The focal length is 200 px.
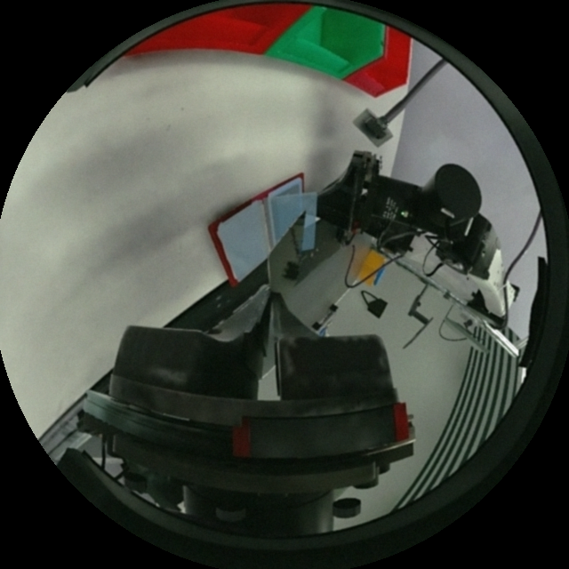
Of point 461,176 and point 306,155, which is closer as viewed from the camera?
point 461,176

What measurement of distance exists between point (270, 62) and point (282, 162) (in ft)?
0.409

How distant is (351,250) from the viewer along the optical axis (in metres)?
0.621

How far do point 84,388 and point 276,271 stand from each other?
284 mm

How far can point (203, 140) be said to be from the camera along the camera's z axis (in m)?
0.131

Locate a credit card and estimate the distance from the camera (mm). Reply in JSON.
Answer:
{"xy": [282, 255], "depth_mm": 132}

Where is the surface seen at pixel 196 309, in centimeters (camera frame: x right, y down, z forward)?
(-11.4, 3.3, 24.3)

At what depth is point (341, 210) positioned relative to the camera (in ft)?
0.820

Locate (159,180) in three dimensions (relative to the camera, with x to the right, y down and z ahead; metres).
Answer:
(-0.101, -0.084, 0.126)

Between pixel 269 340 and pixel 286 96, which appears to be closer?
pixel 286 96

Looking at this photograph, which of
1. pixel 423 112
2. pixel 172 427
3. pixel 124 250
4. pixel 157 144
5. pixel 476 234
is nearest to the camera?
pixel 172 427

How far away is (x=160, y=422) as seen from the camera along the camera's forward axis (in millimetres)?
29

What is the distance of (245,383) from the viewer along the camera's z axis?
7.6 centimetres

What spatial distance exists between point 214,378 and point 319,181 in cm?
31.9

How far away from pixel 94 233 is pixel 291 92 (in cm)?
23.6

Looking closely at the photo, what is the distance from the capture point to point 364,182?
0.746 ft

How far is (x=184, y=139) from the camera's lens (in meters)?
0.119

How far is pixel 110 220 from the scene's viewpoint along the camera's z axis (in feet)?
0.361

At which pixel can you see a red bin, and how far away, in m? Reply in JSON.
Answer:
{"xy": [380, 82], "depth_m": 0.173}
